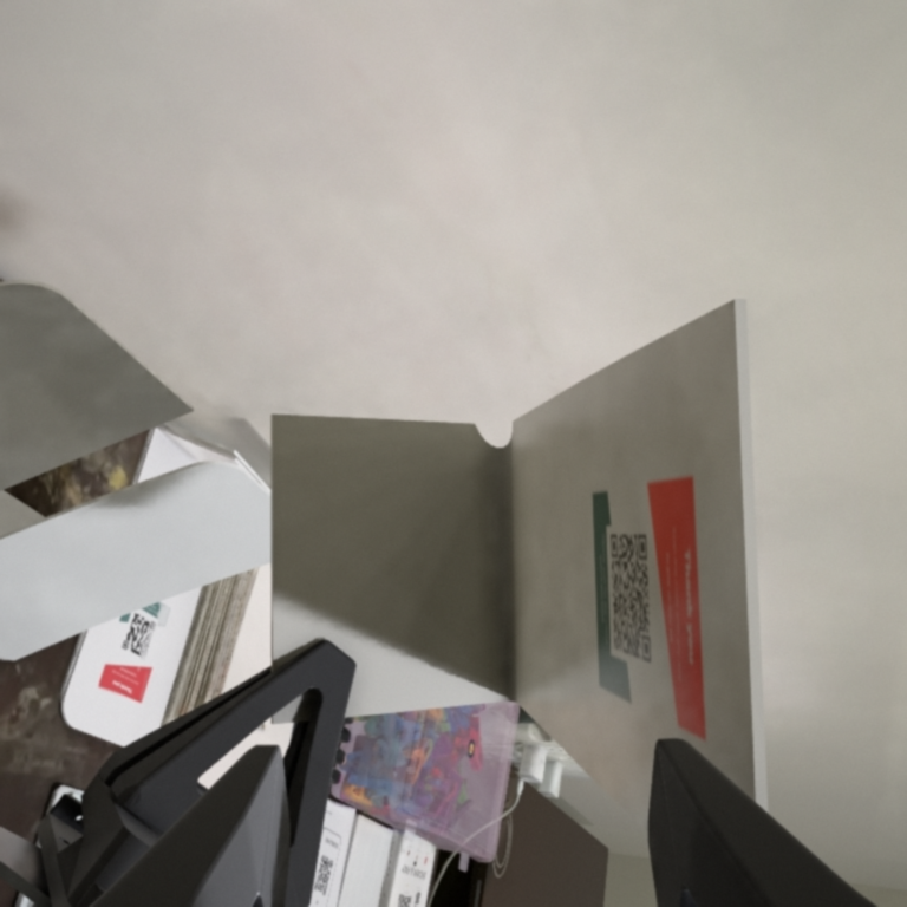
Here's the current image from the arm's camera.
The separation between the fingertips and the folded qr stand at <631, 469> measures 0.116 metres.
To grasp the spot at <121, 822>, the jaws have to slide left.
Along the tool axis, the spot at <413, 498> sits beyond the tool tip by 0.224 metres.
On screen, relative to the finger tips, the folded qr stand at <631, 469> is higher.
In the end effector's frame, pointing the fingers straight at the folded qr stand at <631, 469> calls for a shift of 0.037 metres to the right and 0.016 metres down.
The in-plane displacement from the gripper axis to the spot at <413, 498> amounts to 0.014 metres to the left and 0.083 metres down.
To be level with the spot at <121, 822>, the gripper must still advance 0.114 metres.
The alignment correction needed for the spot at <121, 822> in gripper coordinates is 0.089 metres to the left and 0.122 metres down.
